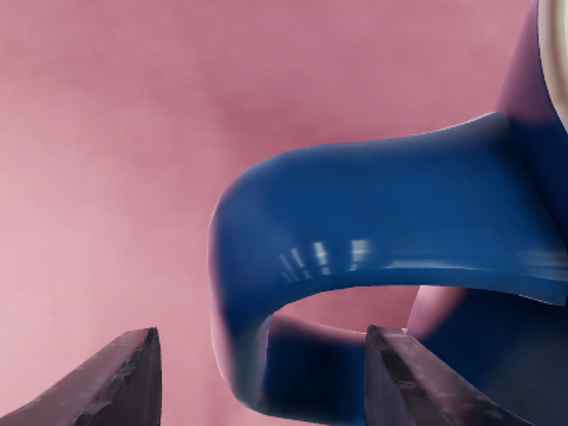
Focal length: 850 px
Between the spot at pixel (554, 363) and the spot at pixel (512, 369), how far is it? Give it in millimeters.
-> 11 millimeters
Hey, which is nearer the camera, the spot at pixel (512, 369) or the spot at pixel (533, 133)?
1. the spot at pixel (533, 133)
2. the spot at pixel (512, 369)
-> 1
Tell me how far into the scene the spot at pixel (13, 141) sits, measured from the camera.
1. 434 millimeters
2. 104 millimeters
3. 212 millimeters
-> 3
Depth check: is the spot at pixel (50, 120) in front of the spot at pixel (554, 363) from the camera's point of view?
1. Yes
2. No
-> 2
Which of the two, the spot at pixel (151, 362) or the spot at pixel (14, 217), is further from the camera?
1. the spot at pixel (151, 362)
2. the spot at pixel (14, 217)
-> 2
